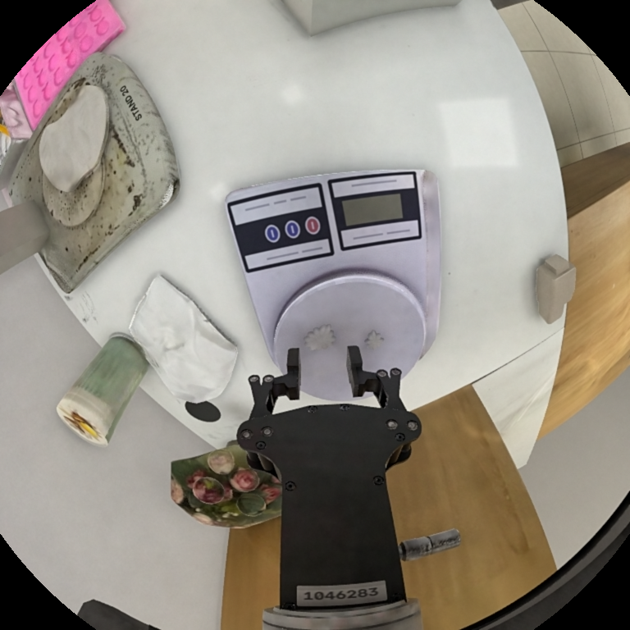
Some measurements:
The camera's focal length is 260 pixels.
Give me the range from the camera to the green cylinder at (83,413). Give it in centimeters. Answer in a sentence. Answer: The green cylinder at (83,413) is at a depth of 16.4 cm.
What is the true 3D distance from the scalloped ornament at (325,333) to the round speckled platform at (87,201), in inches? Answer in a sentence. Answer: The scalloped ornament at (325,333) and the round speckled platform at (87,201) are 9.8 in apart.
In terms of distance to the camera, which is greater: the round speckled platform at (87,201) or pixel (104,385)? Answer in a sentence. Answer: For the round speckled platform at (87,201) versus pixel (104,385), the deeper object is pixel (104,385).
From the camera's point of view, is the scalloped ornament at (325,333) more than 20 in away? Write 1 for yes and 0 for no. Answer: 0
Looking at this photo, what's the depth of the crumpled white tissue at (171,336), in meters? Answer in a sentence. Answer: The range from the camera to the crumpled white tissue at (171,336) is 0.244 m.
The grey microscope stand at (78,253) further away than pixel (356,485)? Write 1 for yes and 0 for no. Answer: 1
